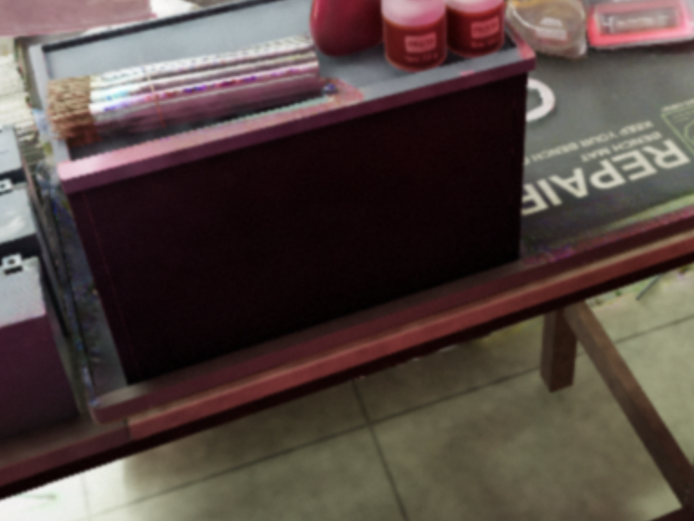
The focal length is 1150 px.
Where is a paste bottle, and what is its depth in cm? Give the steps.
Position in the image: (420, 37)
Edges: (383, 28), (445, 28)
Size in pixels = 445 − 383 = 62 px
True size ≈ 3.9 cm
Distance = focal length × true size / size in pixels = 1150 × 3.9 / 62 = 72.3 cm
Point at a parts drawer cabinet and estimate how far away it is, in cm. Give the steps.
Position in the image: (194, 254)
Edges: (87, 260), (525, 119)
Size in pixels = √((525 − 87)² + (260 − 119)²) = 460 px
True size ≈ 29.5 cm
Distance = focal length × true size / size in pixels = 1150 × 29.5 / 460 = 73.8 cm
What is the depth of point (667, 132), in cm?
101.8
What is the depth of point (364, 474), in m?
1.638
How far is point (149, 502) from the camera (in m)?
1.596
